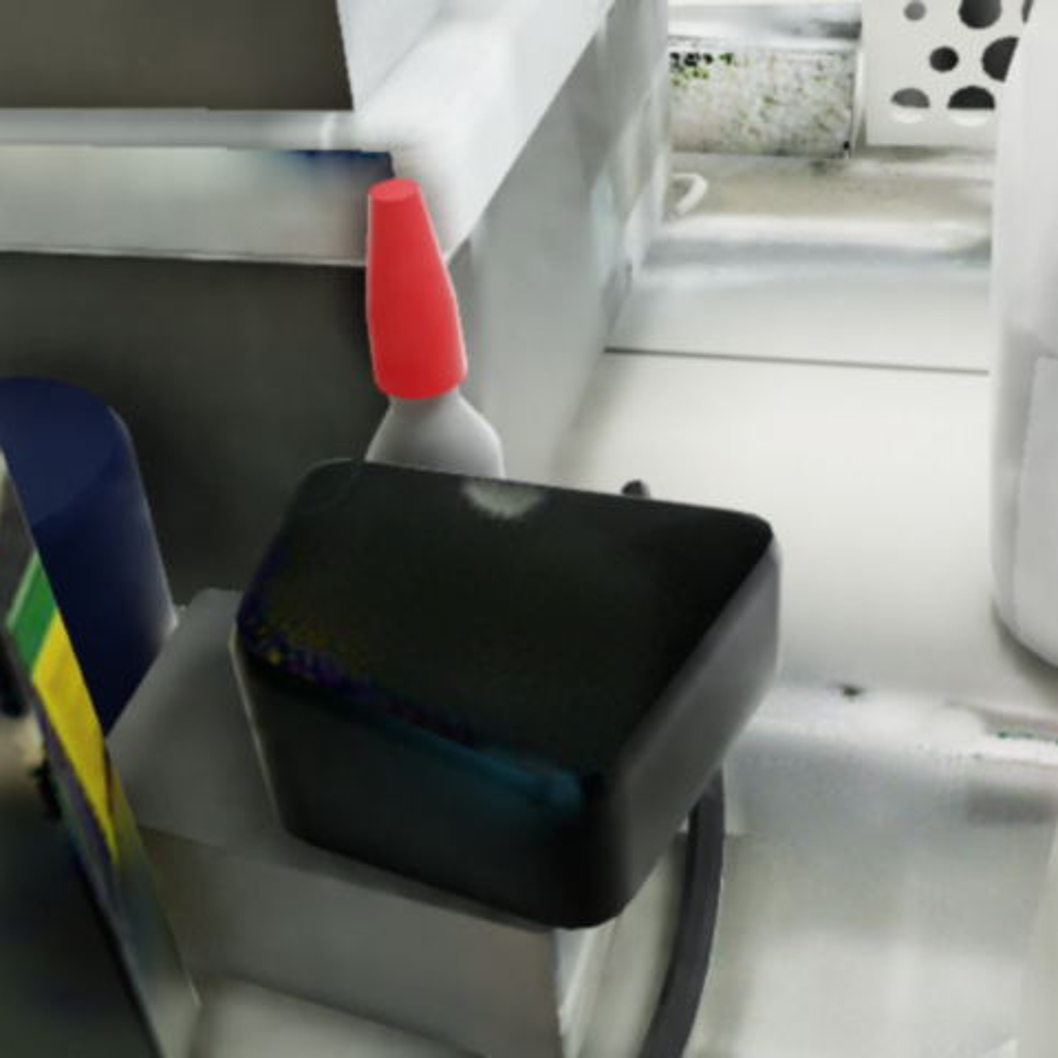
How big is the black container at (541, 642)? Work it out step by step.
Physical size ≈ 7.9 cm
Edges: (233, 664), (742, 731)
Size in pixels = sqrt((742 - 233)^2 + (731 - 664)^2) = 513 px
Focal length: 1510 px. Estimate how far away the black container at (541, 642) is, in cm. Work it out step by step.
Depth = focal length * physical size / size in pixels = 1510 * 7.9 / 513 = 23.3 cm
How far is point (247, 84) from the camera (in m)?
0.25
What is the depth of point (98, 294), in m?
0.29
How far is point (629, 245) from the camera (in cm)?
41.8
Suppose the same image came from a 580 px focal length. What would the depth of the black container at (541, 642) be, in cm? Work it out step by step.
Depth = focal length * physical size / size in pixels = 580 * 7.9 / 513 = 8.9 cm
